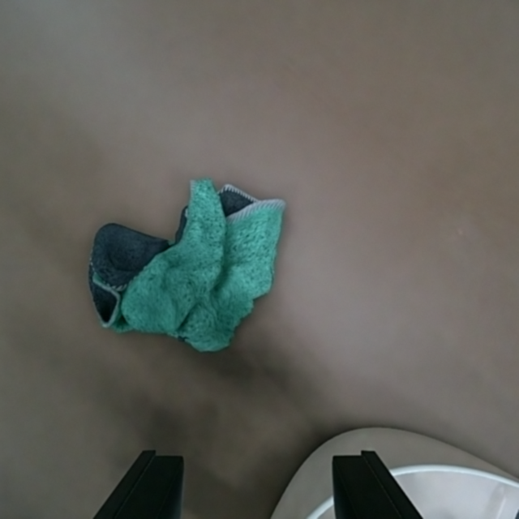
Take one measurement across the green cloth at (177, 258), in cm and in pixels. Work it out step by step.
Physical span ≈ 13.8 cm
Opposite edges: (94, 239), (273, 280)
Span in the image = √((273 - 94)² + (280 - 239)²) = 184 px
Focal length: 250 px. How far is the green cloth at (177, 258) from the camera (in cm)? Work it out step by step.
Depth = focal length × physical span / span in the image = 250 × 13.8 / 184 = 18.8 cm
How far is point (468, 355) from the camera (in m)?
0.196
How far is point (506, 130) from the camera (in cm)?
21.8
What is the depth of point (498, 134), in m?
0.217
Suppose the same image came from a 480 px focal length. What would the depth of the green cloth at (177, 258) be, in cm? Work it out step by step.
Depth = focal length × physical span / span in the image = 480 × 13.8 / 184 = 36.0 cm
